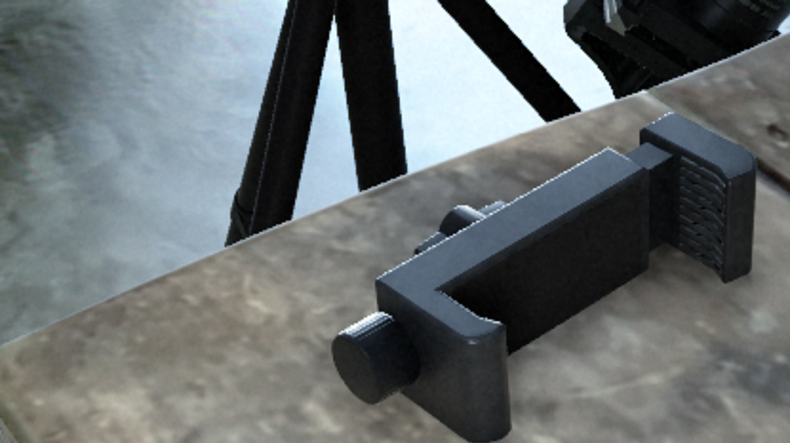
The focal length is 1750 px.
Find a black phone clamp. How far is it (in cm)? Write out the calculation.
Pixel: (511, 255)
Opposite edges: (363, 401), (757, 178)
Apparent size = √((757 − 363)² + (401 − 178)²) = 453 px
Actual size ≈ 10.6 cm
Distance from the camera = focal length × actual size / apparent size = 1750 × 10.6 / 453 = 40.9 cm
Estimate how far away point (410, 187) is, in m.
0.453
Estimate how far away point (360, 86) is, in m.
0.711
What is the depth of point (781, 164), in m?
0.468
